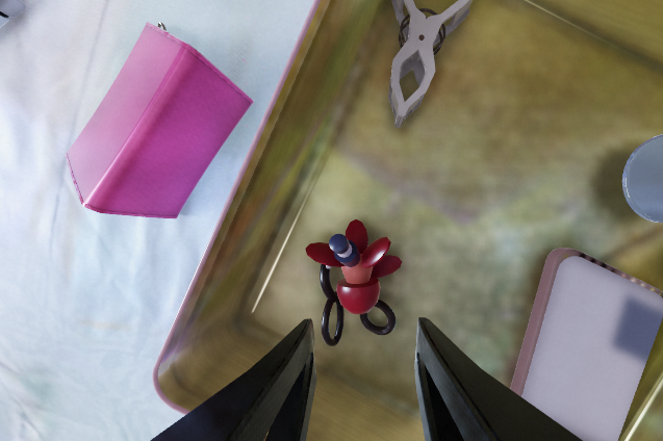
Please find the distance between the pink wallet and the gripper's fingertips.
0.14 m.

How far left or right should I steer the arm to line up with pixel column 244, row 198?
Left: 0.06 m.

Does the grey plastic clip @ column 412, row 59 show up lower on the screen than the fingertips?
No.

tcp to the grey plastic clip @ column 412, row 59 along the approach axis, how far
0.11 m.

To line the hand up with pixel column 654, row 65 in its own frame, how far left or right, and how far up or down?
Right: 0.19 m / up: 0.11 m.

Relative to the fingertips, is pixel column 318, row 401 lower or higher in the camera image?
Lower.

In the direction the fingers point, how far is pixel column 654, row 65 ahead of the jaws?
0.11 m.

